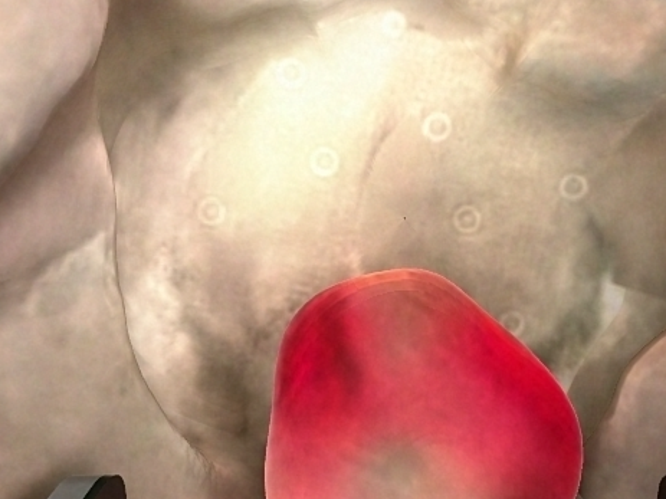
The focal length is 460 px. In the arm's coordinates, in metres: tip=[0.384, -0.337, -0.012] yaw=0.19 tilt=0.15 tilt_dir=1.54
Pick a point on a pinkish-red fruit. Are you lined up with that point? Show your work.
Pinkish-red fruit: at (436, 446)
Spot straight below the gripper: (384, 459)
Gap right in the picture ≈ 0.010 m
Gap up in the picture ≈ 0.001 m
Picture right, in the arm's axes = (cos(yaw), sin(yaw)) = (cos(0.19), sin(0.19)) = (0.982, 0.189)
Picture up, in the arm's axes = (-sin(yaw), cos(yaw)) = (-0.189, 0.982)
Move = gap right * picture right + gap up * picture up = 0.010 * (0.982, 0.189) + 0.001 * (-0.189, 0.982) = (0.010, 0.003) m
Target = tip + move = (0.384, -0.337) + (0.010, 0.003) = (0.394, -0.334) m
Distance to move = sqrt(0.010^2 + 0.003^2) = 0.010 m
Lined up (within 0.02 m)? 0.010 < 0.02, so yes
